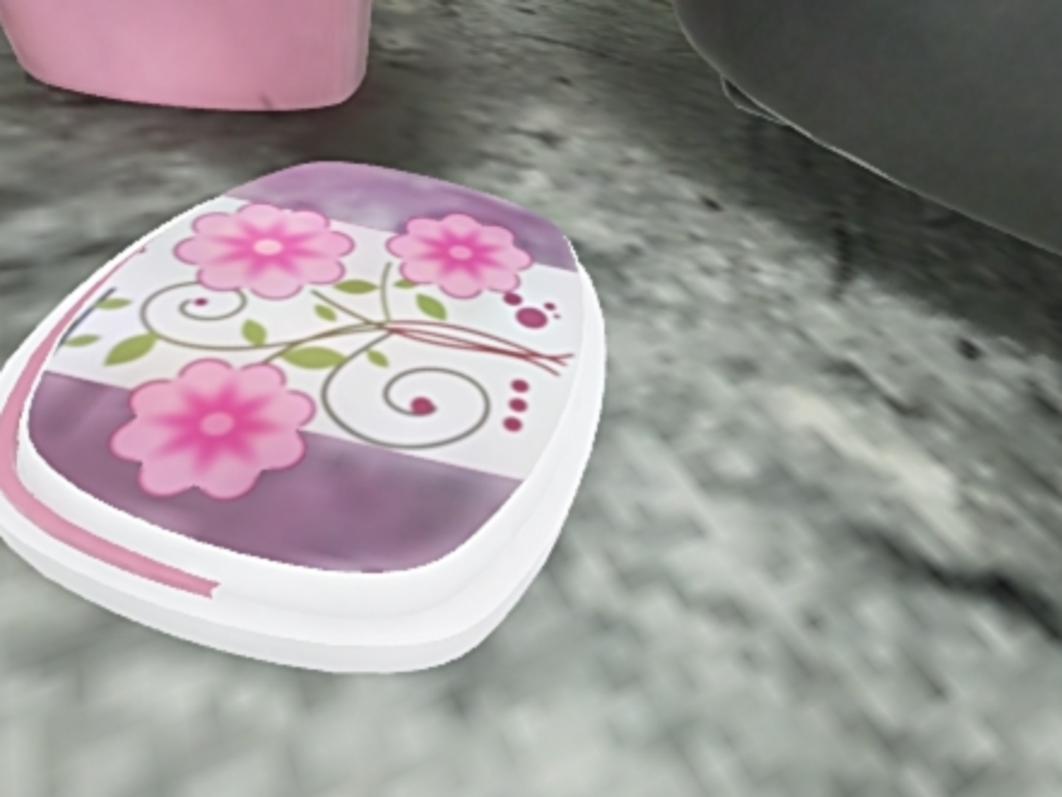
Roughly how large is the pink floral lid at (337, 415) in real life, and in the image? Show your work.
True span ≈ 14.2 cm
Edges: (46, 319), (575, 495)
Span in pixels = √((575 − 46)² + (495 − 319)²) = 558 px
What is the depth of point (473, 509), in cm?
14.3
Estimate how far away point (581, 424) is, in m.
0.181
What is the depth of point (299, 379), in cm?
16.1
